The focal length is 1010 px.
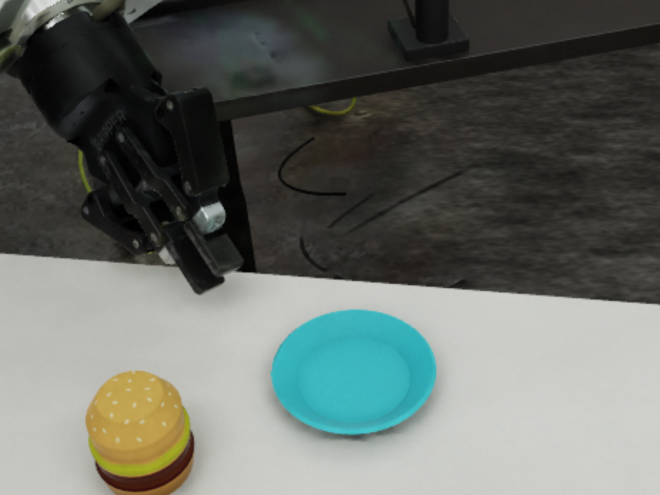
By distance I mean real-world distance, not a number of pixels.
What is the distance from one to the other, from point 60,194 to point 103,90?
1555 mm

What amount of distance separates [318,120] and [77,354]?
1.66 metres

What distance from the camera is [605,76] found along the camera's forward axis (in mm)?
2306

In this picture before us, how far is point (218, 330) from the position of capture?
633 mm

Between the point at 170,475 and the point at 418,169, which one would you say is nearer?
the point at 170,475

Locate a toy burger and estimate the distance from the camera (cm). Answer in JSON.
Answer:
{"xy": [150, 464], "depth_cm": 51.7}

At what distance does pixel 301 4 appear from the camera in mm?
929

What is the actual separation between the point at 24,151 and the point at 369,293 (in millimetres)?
1731

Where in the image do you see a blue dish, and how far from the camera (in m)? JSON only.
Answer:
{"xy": [351, 348], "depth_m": 0.609}

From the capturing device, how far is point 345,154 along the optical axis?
2138 mm

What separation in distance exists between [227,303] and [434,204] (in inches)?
54.14

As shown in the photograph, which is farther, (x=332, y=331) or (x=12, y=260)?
(x=12, y=260)

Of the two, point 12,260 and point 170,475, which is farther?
point 12,260

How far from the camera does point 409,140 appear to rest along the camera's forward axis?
7.095ft

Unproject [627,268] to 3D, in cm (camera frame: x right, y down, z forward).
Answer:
(53.8, 3.9, 182.1)

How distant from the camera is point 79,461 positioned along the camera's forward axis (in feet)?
1.85

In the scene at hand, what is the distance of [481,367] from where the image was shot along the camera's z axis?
1.956 ft

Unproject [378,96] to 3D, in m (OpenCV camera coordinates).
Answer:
(0.110, -0.344, 2.300)

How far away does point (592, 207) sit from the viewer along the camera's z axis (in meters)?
1.96
